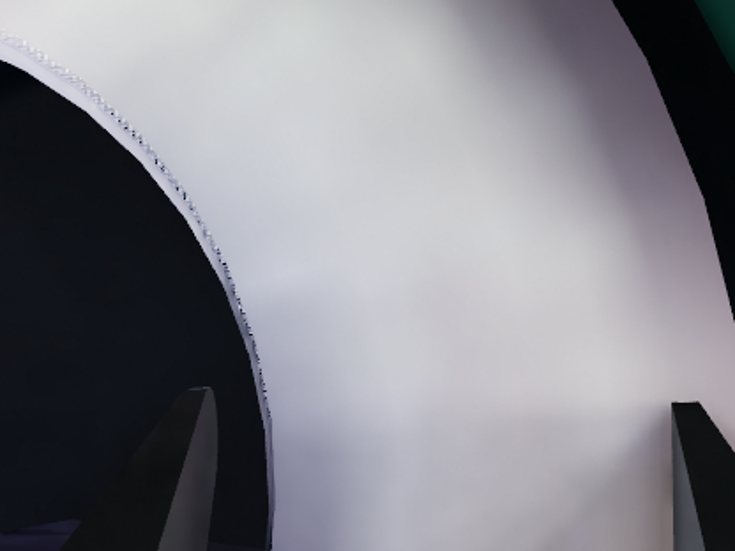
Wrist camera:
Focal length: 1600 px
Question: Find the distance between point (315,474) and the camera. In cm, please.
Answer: Roughly 10.6 cm

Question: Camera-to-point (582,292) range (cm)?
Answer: Roughly 10.9 cm

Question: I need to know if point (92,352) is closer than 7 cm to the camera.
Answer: No

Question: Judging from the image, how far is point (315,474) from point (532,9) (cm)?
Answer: Roughly 3.6 cm

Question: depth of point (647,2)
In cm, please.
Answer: Roughly 19.7 cm

